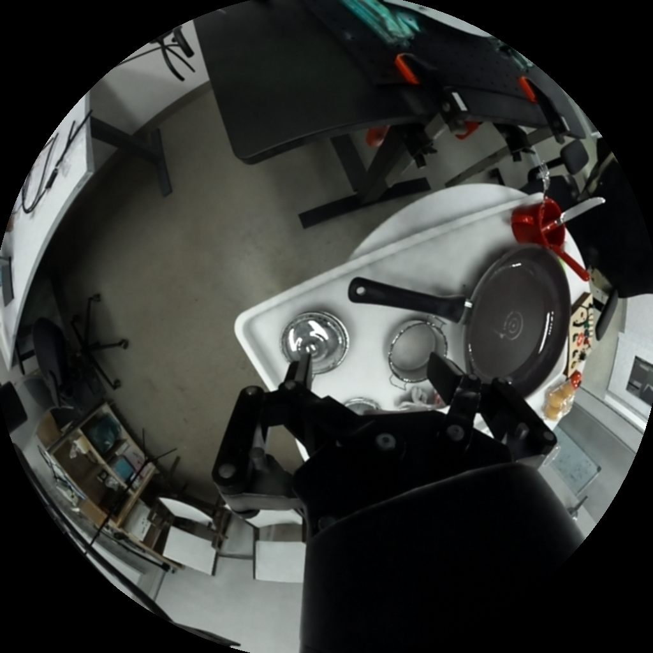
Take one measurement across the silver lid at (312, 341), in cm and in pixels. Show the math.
True span ≈ 9.3 cm
Edges: (282, 330), (343, 353)
Span in the image = √((343 - 282)² + (353 - 330)²) = 65 px
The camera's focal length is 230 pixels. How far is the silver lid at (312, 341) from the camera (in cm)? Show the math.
Depth = focal length · true span / span in the image = 230 · 9.3 / 65 = 32.9 cm
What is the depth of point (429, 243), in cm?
31.7
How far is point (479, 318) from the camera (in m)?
0.346
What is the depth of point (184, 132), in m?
0.796
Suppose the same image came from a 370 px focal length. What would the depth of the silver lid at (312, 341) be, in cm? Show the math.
Depth = focal length · true span / span in the image = 370 · 9.3 / 65 = 52.9 cm
